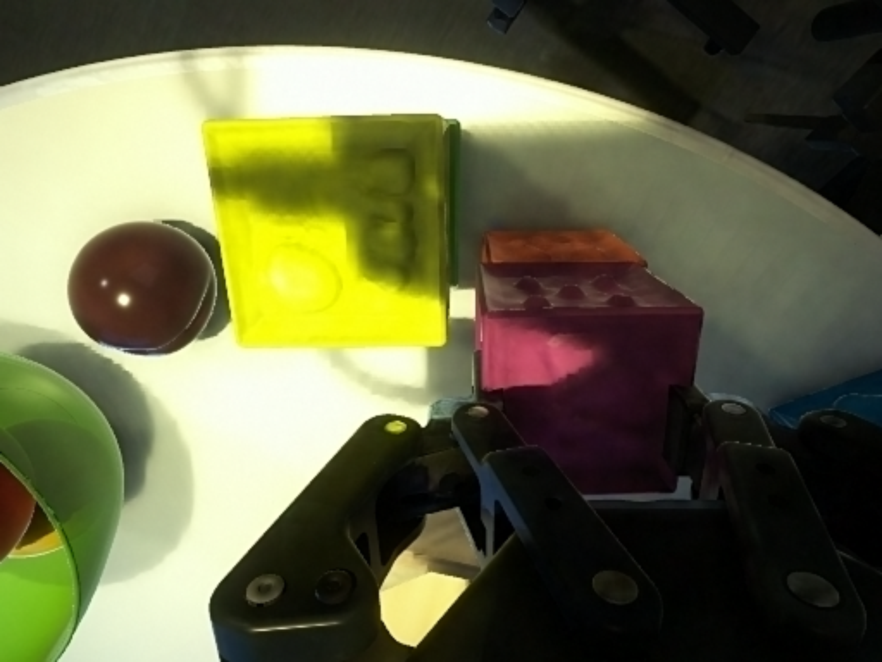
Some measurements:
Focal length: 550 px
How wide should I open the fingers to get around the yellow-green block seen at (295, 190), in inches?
Best guess: 2.1 inches.
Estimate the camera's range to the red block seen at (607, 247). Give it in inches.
It's roughly 8.3 inches from the lens.
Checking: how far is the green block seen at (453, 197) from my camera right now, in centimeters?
The camera is 17.7 centimeters from the green block seen at (453, 197).
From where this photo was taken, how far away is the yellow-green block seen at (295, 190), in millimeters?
It's about 128 millimeters away.
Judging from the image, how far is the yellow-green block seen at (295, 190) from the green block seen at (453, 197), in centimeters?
My estimate is 6.3 centimeters.
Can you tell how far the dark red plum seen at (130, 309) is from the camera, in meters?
It's 0.196 meters away.
